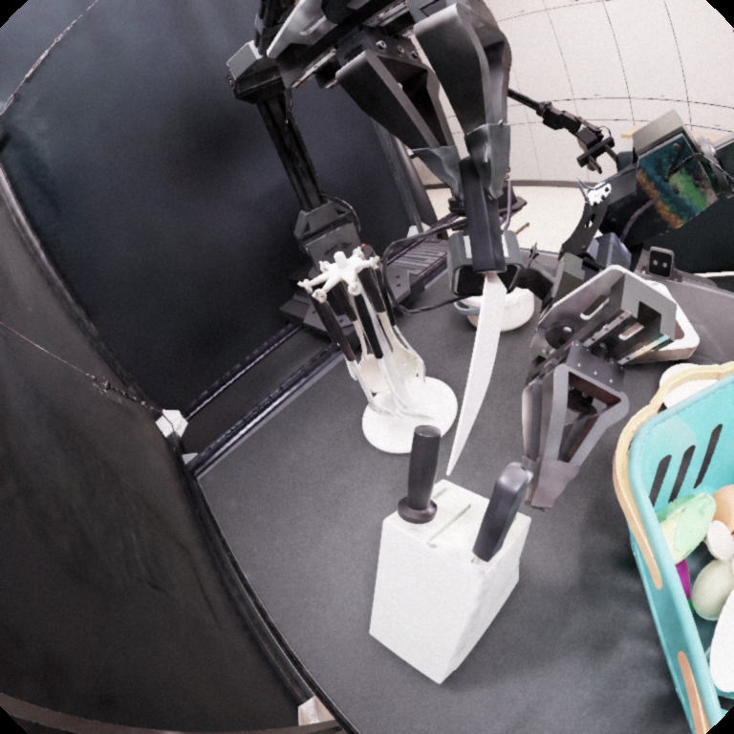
> So how far is the black handled sharpening rod at [421, 454] from the black handled knife at [485, 226]?
A: 1.18 m
B: 0.25 m
C: 0.11 m
D: 0.54 m
C
> The black handled sharpening rod at [421, 454] vs the black handled knife at [485, 226]: is the first one nearer the camera?
A: No
B: Yes
A
> Measured from the camera, is pixel [426, 283] farther than pixel [223, 562]?
A: No
B: Yes
B
> Depth of the kitchen utensil at [379, 278] from the viewer?
A: 0.82 m
B: 1.36 m
C: 0.30 m
D: 0.50 m
C
> depth check: pixel [509, 65] vs pixel [488, 655], which is farther
A: pixel [488, 655]
B: pixel [509, 65]
A
